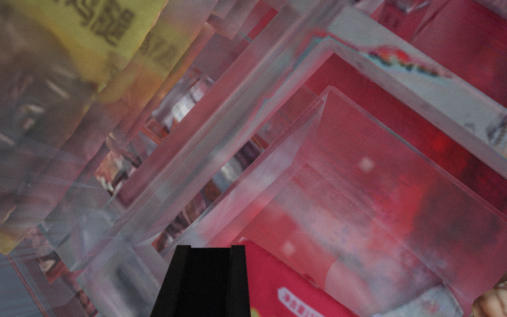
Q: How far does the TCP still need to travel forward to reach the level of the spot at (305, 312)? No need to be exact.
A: ~1 cm
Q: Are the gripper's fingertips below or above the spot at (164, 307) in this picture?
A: above
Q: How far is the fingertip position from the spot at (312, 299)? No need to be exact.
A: ~6 cm
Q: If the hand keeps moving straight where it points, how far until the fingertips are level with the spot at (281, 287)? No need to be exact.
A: ~2 cm
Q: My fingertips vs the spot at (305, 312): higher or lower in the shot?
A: higher
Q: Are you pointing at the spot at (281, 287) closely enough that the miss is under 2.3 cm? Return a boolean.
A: false
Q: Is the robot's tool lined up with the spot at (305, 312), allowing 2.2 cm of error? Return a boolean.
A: false
